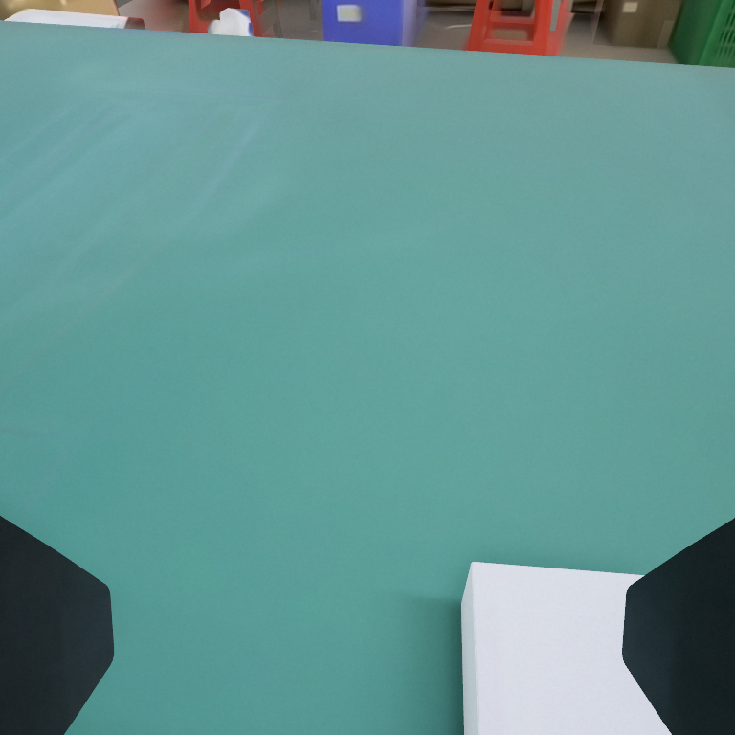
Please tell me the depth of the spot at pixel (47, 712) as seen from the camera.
7.0 cm
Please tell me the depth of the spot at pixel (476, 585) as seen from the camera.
17.7 cm
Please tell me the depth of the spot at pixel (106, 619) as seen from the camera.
8.5 cm
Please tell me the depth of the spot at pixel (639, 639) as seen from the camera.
8.2 cm
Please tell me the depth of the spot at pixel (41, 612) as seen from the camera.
6.8 cm
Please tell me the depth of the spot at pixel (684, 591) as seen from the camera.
7.0 cm
